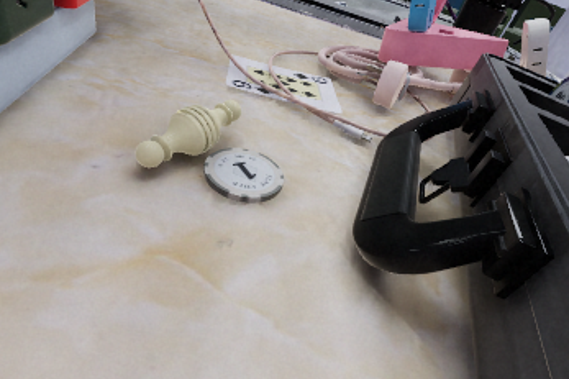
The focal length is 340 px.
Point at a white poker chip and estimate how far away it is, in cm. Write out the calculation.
Position in the image: (238, 164)
Edges: (203, 175), (283, 175)
Apparent size = 283 - 203 = 80 px
True size ≈ 4.0 cm
Distance = focal length × true size / apparent size = 340 × 4.0 / 80 = 17.0 cm
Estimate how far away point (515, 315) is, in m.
0.10
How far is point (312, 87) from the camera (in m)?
0.28
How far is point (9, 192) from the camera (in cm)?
12.5
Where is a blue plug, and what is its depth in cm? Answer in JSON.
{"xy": [423, 13], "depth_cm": 30.7}
